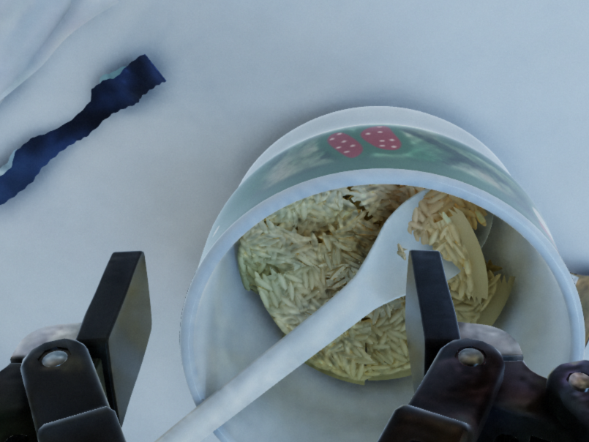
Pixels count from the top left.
camera to the white plastic spoon located at <276, 364> distance pls
25.7 cm

What's the z-distance of the small dark blue strip located at <13, 181> from the camera?
31.5 cm

what's the real distance the white plastic spoon located at <276, 364> to the surface at <282, 266>
4.9 cm

Quick one: depth of the surface at <141, 81>?
28.8 cm

